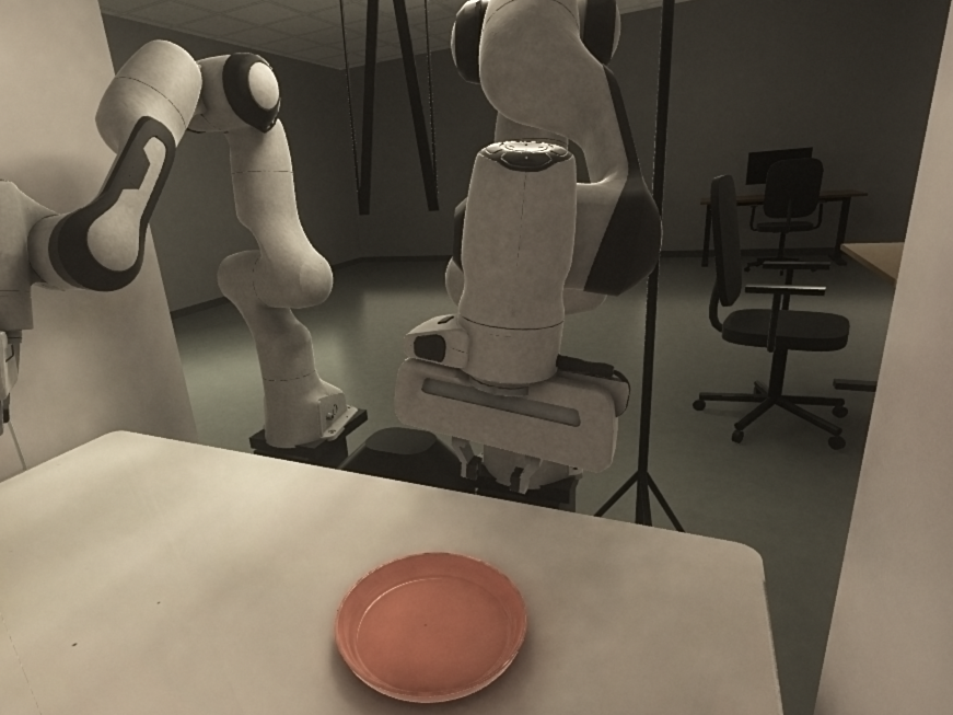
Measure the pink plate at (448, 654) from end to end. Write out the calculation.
Real size ≈ 19.2 cm
Opposite edges: (335, 627), (526, 627)
Apparent size = 526 − 335 = 191 px
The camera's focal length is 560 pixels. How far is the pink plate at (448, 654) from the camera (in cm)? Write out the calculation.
Depth = focal length × real size / apparent size = 560 × 19.2 / 191 = 56.3 cm
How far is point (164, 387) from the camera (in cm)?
130.5
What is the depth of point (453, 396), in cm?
50.2
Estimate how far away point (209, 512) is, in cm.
83.6
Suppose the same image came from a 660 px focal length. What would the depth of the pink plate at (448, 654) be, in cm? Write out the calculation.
Depth = focal length × real size / apparent size = 660 × 19.2 / 191 = 66.3 cm
